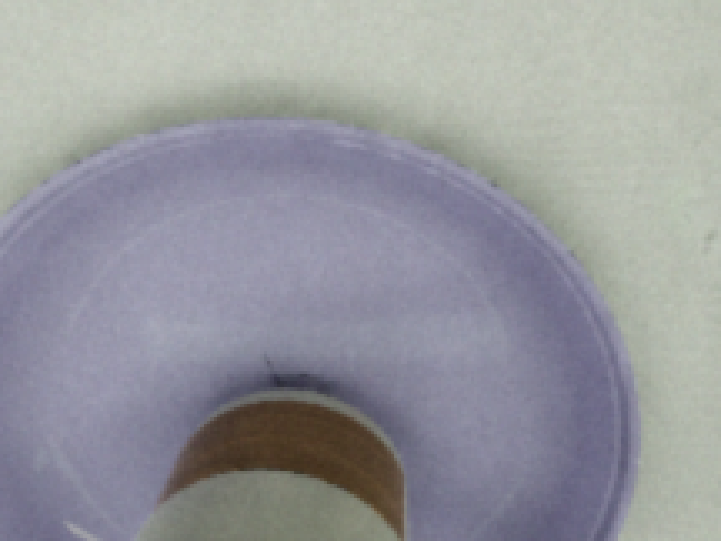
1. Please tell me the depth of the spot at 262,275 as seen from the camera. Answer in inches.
9.0
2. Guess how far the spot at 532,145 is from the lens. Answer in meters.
0.213
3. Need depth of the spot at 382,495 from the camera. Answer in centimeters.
20.3
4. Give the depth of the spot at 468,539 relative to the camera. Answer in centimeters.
26.5
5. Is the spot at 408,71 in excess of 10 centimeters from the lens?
yep
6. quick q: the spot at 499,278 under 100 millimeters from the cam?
nope
